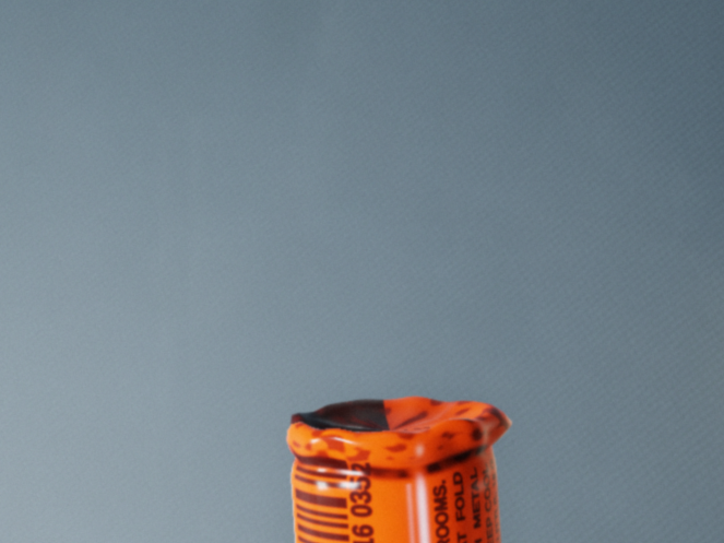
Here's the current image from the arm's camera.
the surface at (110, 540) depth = 23.2cm
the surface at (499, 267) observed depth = 23.2cm
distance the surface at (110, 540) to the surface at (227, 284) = 4.1cm
